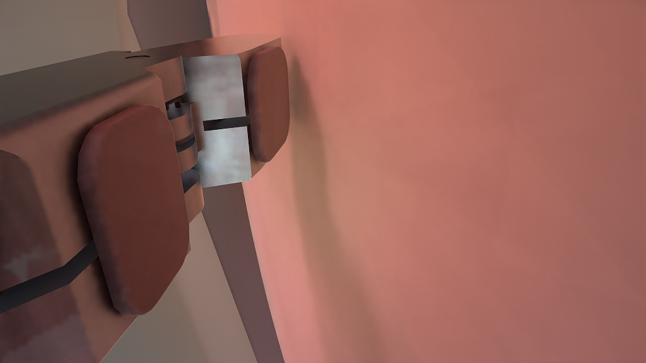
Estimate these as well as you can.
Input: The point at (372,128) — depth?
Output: roughly 0.091 m
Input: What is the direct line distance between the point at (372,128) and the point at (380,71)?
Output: roughly 0.013 m
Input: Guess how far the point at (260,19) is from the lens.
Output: roughly 0.184 m
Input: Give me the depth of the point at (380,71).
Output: roughly 0.083 m
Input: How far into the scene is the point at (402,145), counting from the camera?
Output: roughly 0.079 m
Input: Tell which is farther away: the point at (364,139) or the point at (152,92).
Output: the point at (364,139)
